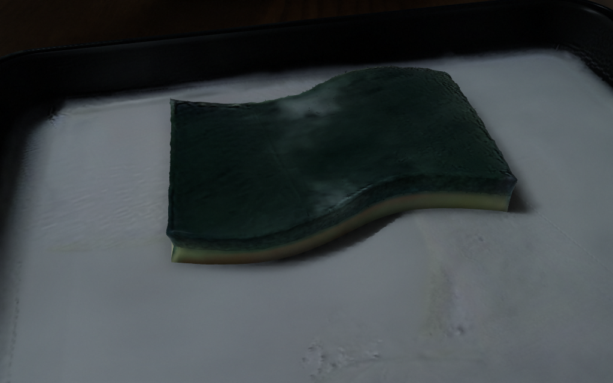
Input: What size is the green sponge along its longest edge?
Output: 0.110 metres
Input: Depth to the green sponge, please.
Output: 0.152 metres
